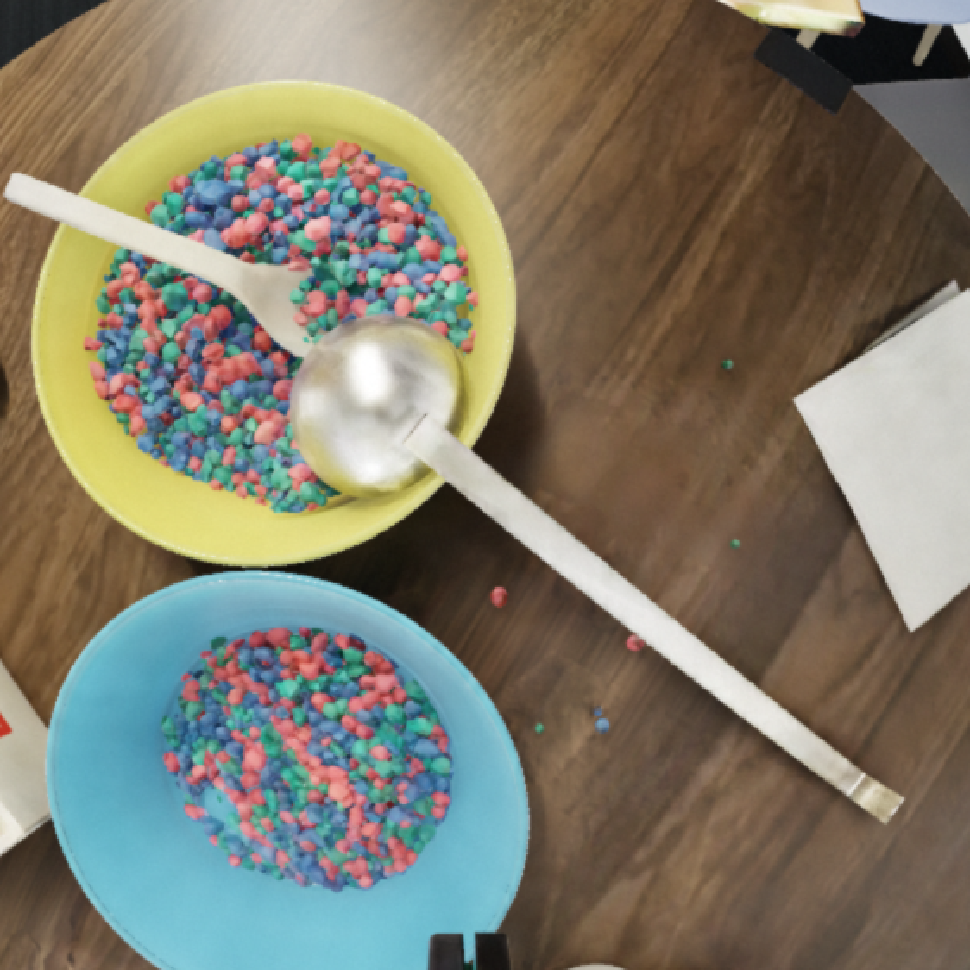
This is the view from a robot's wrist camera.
How far must you still advance to be level with the blue bowl seen at (x=213, y=901)?
[1] 19.8 centimeters
[2] 13.7 centimeters
[2] 13.7 centimeters
By how much should the gripper move forward to bring its tips level with the wooden box seen at (x=2, y=758)?
[1] 19.8 centimeters
[2] 12.5 centimeters
[2] 12.5 centimeters
How far from the camera would you say the ladle seen at (x=394, y=411) is?
[1] 9.1 centimeters
[2] 22.7 centimeters
[3] 14.4 centimeters
[2] 22.7 centimeters
Work out how far left or right the ladle seen at (x=394, y=411) is from the claw.
[1] right by 2.0 centimeters
[2] left by 2.0 centimeters
[2] left by 2.0 centimeters
